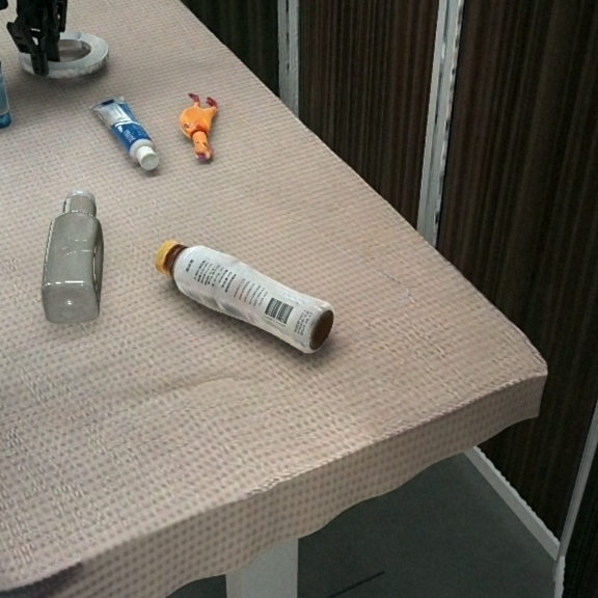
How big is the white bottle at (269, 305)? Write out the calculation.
Real size ≈ 20.1 cm
Endpoints: (172, 258), (328, 334)
Size in pixels = √((328 − 172)² + (334 − 258)²) = 174 px
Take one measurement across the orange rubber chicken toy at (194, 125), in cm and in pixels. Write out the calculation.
Real size ≈ 4.1 cm
Endpoints: (179, 124), (209, 127)
Size in pixels = √((209 − 179)² + (127 − 124)²) = 30 px
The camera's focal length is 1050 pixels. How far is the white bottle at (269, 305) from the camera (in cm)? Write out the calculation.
Depth = focal length × real size / size in pixels = 1050 × 20.1 / 174 = 121.3 cm
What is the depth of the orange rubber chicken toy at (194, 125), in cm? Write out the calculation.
Depth = focal length × real size / size in pixels = 1050 × 4.1 / 30 = 143.5 cm
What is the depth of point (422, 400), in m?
1.125
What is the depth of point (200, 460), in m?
1.038
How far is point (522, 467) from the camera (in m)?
1.775
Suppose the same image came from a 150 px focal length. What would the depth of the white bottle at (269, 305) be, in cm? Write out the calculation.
Depth = focal length × real size / size in pixels = 150 × 20.1 / 174 = 17.3 cm
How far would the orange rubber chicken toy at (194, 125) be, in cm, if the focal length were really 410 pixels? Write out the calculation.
Depth = focal length × real size / size in pixels = 410 × 4.1 / 30 = 56.0 cm
